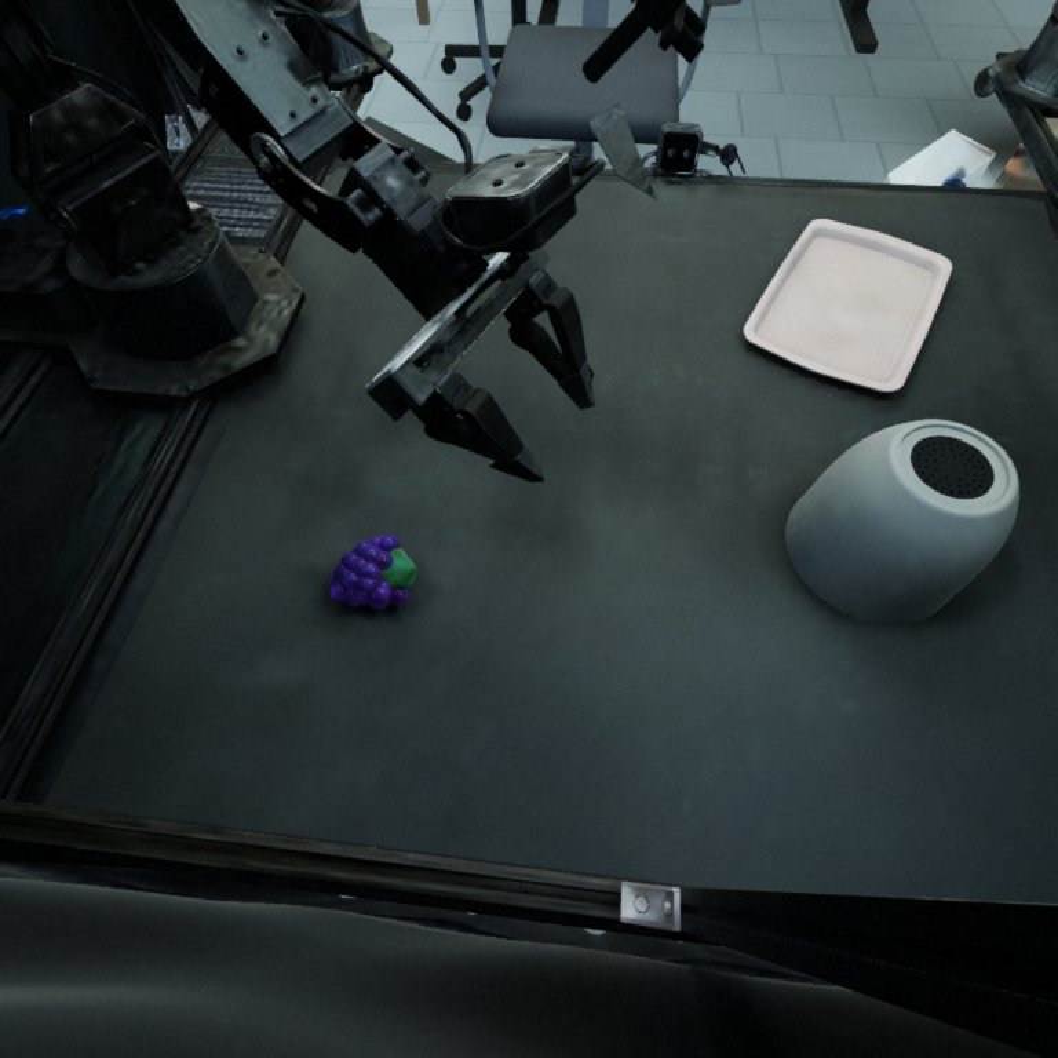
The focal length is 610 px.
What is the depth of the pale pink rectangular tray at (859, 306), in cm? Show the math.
True size ~ 15.1 cm
Opposite edges: (775, 273), (926, 333)
Size in pixels = sqrt((926 - 775)**2 + (333 - 273)**2) = 162 px
Depth = focal length * true size / size in pixels = 610 * 15.1 / 162 = 56.9 cm
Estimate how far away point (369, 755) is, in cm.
39.8
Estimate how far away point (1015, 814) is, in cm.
37.5
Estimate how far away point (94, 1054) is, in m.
0.096
